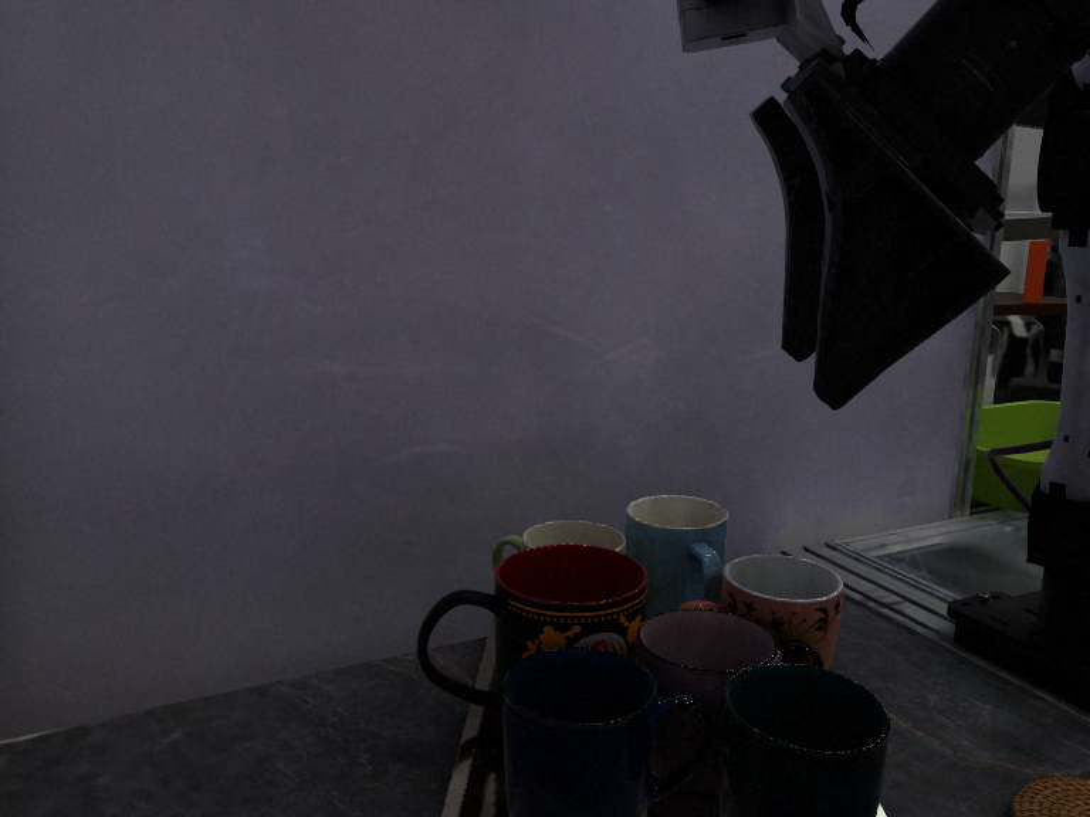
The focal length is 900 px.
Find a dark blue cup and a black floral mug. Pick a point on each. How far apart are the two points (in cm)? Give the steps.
Dark blue cup: pixel (557, 759), depth ≈ 48.6 cm
Black floral mug: pixel (578, 610), depth ≈ 56.3 cm
Offset across the image ≈ 6.5 cm
Depth offset = 56.3 - 48.6 = 7.7 cm
Distance = sqrt(offset across the image^2 + depth offset^2) = sqrt(6.5^2 + 7.7^2) = 10.1 cm
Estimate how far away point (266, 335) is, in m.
0.695
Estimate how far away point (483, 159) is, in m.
0.743
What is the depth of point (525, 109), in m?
0.751
